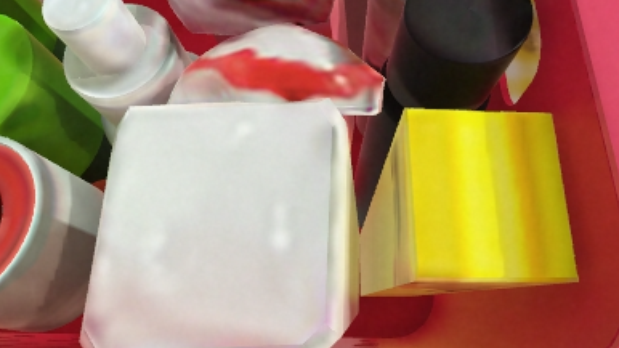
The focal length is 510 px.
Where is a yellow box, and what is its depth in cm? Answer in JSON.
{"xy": [470, 194], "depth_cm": 9.2}
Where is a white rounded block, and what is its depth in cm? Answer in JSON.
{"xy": [255, 191], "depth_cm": 8.7}
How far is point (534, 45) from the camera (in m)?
0.248
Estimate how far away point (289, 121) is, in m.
0.092
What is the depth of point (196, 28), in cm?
11.8
